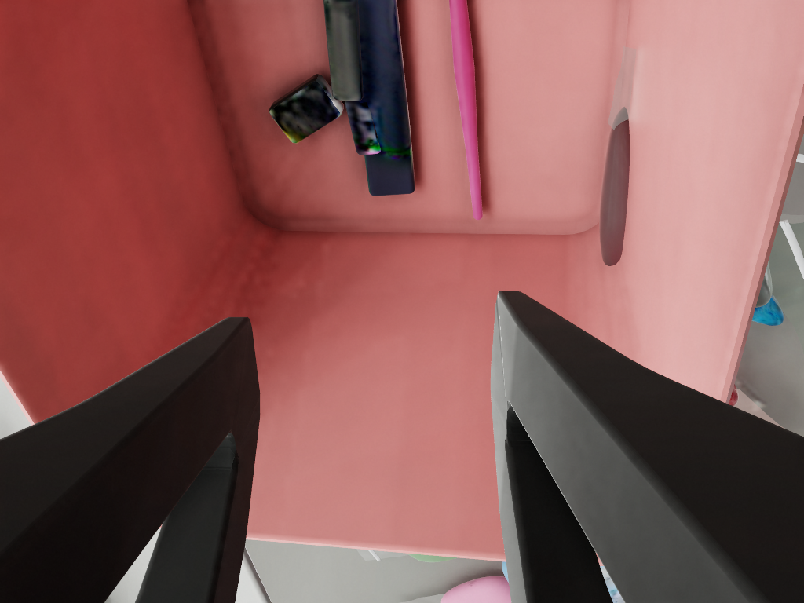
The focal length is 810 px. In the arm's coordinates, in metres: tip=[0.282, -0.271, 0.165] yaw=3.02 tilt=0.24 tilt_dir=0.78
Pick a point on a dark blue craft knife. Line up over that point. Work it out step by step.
Dark blue craft knife: at (388, 159)
Spot straight below the gripper: above the image
Error right in the image ≈ -0.021 m
Error up in the image ≈ -0.060 m
Image right, in the arm's axes = (cos(yaw), sin(yaw)) = (cos(3.02), sin(3.02)) = (-0.993, 0.121)
Image up, in the arm's axes = (-sin(yaw), cos(yaw)) = (-0.121, -0.993)
Move = error right · image right + error up · image up = -0.021 · (-0.993, 0.121) + (-0.060) · (-0.121, -0.993) = (0.028, 0.057) m
Target = tip + move = (0.282, -0.271) + (0.028, 0.057) = (0.310, -0.214) m
Length of the move = √(0.028² + 0.057²) = 0.064 m
Lined up to begin with (within 0.02 m)? 0.064 ≥ 0.02, so no
